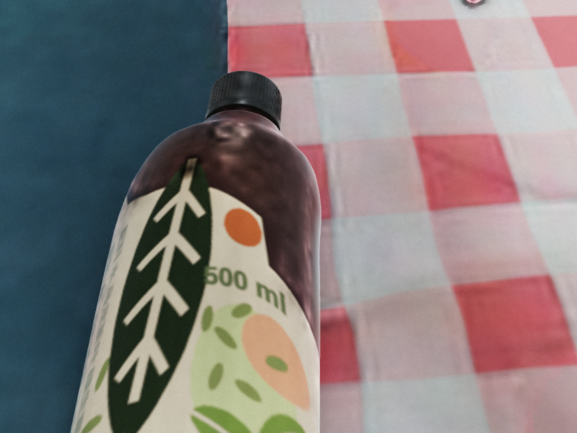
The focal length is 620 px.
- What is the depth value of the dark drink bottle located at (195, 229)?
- 17.4 centimetres
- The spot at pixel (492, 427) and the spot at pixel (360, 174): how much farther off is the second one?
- 6.0 centimetres
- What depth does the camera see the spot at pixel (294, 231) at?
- 18.7 centimetres
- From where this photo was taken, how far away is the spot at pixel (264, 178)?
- 18.9 centimetres
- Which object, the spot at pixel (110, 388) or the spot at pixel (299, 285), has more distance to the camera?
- The spot at pixel (299, 285)
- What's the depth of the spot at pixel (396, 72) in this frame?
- 30.9 centimetres
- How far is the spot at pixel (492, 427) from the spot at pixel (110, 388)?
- 13.1 centimetres
